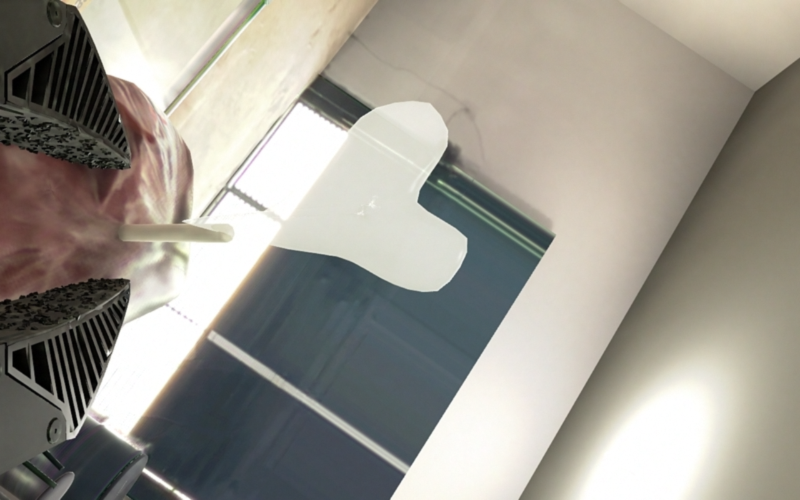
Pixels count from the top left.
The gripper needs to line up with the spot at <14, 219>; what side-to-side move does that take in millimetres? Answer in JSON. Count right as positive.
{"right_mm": -38}
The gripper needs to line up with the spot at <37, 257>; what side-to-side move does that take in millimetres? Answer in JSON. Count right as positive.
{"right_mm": -36}
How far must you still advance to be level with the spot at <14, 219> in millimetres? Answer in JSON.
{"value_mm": 17}
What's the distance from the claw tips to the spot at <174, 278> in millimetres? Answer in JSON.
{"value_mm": 97}
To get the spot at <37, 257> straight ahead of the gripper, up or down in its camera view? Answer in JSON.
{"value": "down"}
